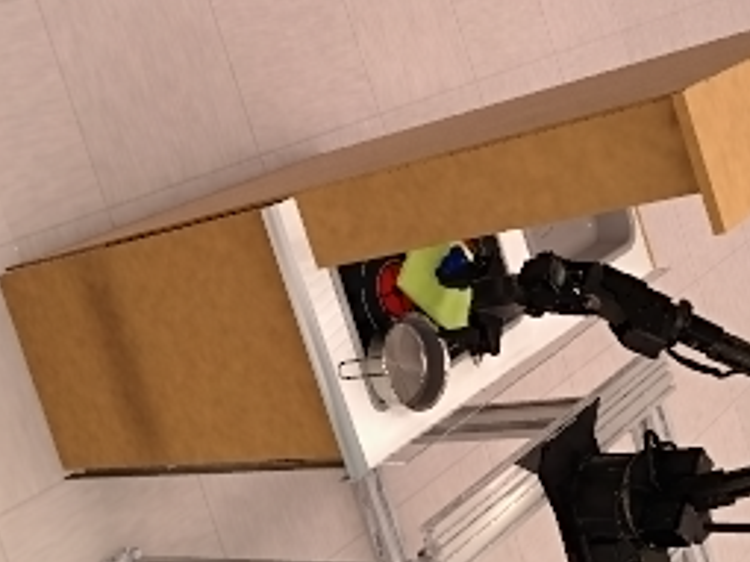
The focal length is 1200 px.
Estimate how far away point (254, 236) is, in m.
1.181
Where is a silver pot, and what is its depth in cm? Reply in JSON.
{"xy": [401, 354], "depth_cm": 121.3}
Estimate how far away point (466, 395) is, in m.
1.284
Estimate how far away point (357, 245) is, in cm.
111.6
